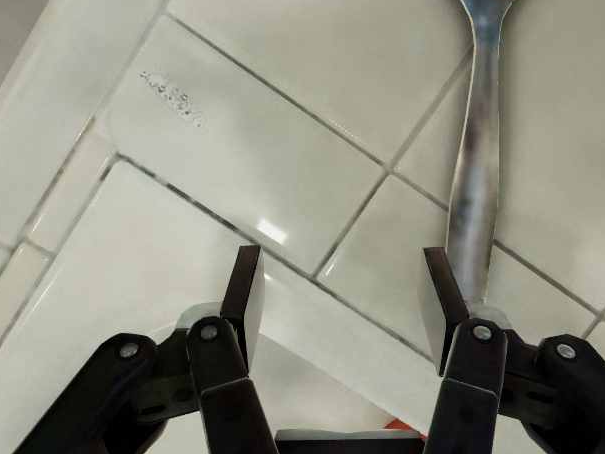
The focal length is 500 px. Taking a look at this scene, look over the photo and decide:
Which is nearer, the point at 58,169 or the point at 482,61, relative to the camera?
the point at 482,61

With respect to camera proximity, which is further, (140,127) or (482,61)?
(140,127)

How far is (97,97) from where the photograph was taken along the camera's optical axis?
209mm

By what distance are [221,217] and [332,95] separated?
6.8cm

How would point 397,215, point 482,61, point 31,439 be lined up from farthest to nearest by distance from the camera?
1. point 397,215
2. point 482,61
3. point 31,439

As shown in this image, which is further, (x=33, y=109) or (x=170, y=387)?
(x=33, y=109)

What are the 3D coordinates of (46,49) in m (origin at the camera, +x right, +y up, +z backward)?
(-0.101, 0.071, -0.205)

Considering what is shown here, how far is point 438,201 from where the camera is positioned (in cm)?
20.8

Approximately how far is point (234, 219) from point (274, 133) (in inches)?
1.56

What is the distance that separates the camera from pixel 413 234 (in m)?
0.210

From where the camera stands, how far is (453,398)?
10.3 cm

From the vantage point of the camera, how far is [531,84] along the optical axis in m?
0.197

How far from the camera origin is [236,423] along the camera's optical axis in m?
0.101

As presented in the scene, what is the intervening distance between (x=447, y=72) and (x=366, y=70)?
33 mm

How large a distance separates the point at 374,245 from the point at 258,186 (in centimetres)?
5.4

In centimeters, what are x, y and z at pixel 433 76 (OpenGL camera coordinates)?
(5.3, 6.0, -19.9)

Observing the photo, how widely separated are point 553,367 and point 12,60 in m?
1.278

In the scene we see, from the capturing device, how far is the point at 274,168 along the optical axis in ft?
0.684

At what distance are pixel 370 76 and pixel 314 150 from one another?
37mm

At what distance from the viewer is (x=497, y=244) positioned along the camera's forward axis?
0.686 feet

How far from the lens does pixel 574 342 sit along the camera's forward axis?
0.396ft

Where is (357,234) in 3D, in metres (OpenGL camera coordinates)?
(0.023, -0.003, -0.211)

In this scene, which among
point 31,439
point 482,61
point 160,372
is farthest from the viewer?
point 482,61
